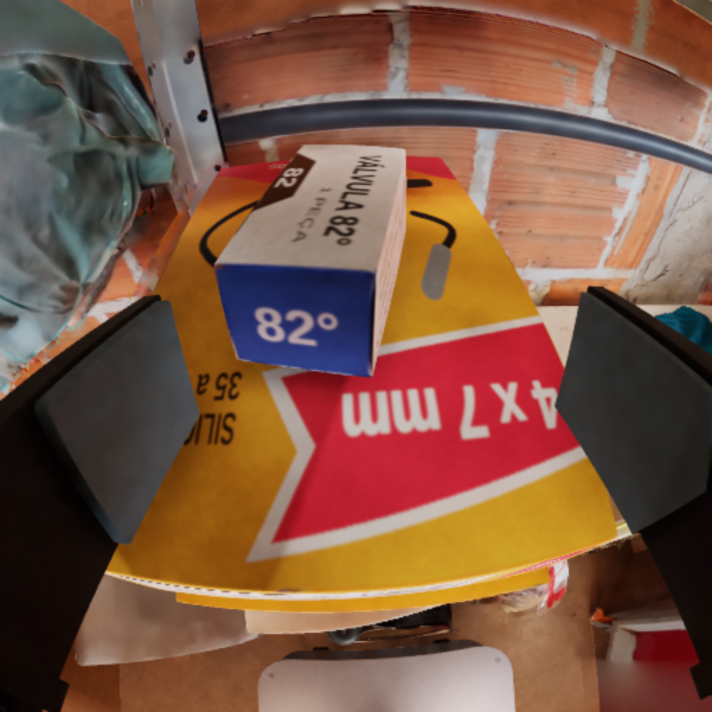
dist the spot at (281, 383) to the small box at (296, 278) (cm): 3
range to the spot at (340, 230) (cm): 8
real distance the spot at (230, 319) to the spot at (358, 415) (cm): 4
depth reading for the small box at (296, 278) (cm): 7
camera depth of the spot at (230, 319) (cm): 8
distance camera to the spot at (228, 463) (cm): 8
